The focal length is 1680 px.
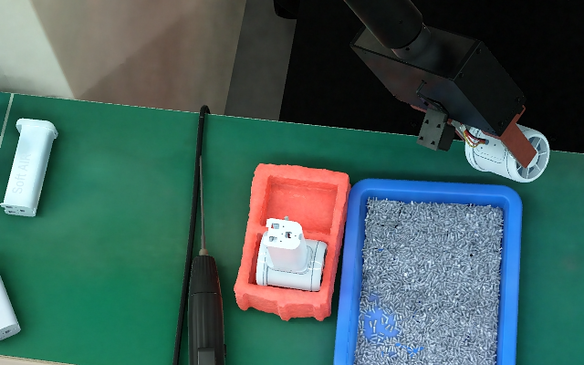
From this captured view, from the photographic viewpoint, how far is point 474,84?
1.445m

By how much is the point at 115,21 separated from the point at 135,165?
0.244m

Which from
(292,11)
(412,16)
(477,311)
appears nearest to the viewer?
(412,16)

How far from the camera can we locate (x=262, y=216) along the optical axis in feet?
5.654

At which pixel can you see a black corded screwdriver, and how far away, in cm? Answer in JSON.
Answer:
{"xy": [204, 286], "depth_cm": 169.8}

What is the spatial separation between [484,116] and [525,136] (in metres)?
0.098

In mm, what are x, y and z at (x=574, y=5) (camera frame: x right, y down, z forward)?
(390, -245, 2326)

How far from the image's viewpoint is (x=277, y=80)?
8.798 ft

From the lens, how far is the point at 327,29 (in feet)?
7.690

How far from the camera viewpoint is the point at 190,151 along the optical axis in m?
1.802

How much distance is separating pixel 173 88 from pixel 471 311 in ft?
2.446

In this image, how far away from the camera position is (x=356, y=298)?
1699 millimetres

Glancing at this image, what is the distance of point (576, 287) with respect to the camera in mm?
1700

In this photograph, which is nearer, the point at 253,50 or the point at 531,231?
the point at 531,231

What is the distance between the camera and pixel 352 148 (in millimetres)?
1787

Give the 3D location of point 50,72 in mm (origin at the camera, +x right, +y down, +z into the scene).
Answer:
(-258, -117, 1798)

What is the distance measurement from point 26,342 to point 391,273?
1.251ft

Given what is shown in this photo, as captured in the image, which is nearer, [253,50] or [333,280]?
[333,280]

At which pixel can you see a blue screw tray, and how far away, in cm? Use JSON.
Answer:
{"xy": [458, 191], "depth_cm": 172.4}
